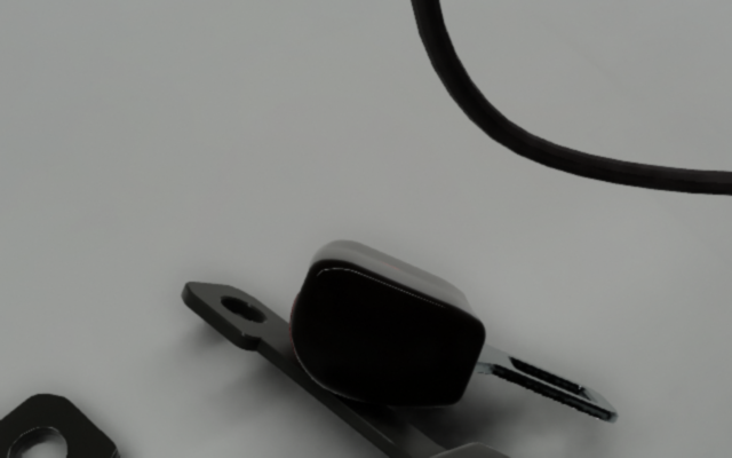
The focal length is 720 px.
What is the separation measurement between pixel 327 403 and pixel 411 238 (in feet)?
0.270

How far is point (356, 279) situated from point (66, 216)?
0.392 ft

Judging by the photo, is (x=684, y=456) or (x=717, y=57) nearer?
(x=684, y=456)

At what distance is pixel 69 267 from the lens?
0.728 feet

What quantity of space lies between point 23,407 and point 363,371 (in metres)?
0.093

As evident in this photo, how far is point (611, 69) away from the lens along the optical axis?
0.313 meters

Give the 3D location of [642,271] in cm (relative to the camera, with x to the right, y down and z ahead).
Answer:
(9.4, 1.5, 24.4)

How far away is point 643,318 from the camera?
0.232 m

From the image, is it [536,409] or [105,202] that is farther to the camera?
[105,202]

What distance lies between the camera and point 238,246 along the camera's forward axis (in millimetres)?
233

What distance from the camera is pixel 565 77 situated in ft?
1.005

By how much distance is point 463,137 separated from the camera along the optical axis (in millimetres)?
276

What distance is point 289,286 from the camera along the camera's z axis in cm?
22.6

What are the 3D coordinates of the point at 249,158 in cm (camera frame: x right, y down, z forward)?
(-4.2, -2.5, 25.8)

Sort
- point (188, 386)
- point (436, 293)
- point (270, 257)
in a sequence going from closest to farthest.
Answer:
point (436, 293)
point (188, 386)
point (270, 257)

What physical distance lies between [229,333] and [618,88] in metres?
0.205

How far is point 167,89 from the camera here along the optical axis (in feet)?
0.908
